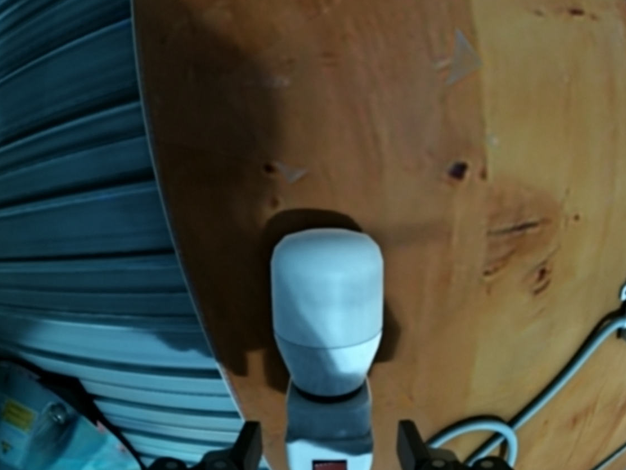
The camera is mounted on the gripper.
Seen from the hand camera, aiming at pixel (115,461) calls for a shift down.
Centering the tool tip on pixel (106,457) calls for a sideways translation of 0.206 m left.
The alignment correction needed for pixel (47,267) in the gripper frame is 0.202 m left and 0.074 m up.
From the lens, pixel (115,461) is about 0.202 m away.
